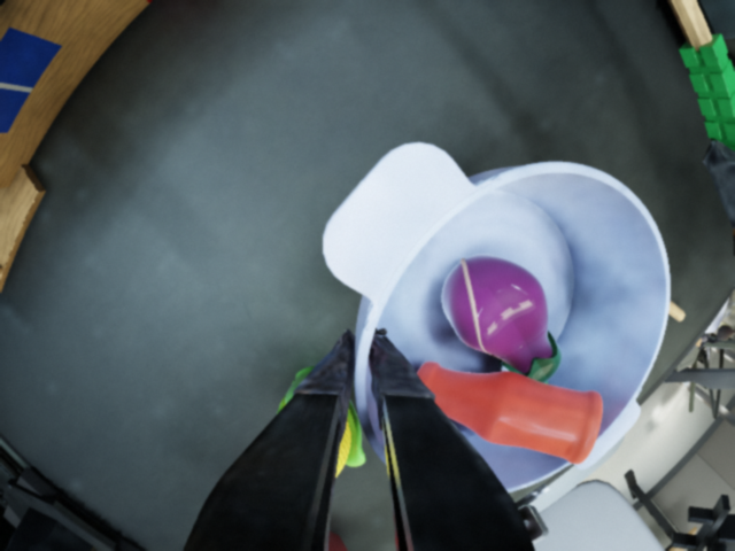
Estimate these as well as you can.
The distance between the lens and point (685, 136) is 0.189 m.
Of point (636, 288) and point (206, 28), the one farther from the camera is point (206, 28).
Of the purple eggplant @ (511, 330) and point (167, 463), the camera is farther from point (167, 463).
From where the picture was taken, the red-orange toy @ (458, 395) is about 0.122 m away.
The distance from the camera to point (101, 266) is 0.173 m.
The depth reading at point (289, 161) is 0.171 m.
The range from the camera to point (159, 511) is 0.245 m.
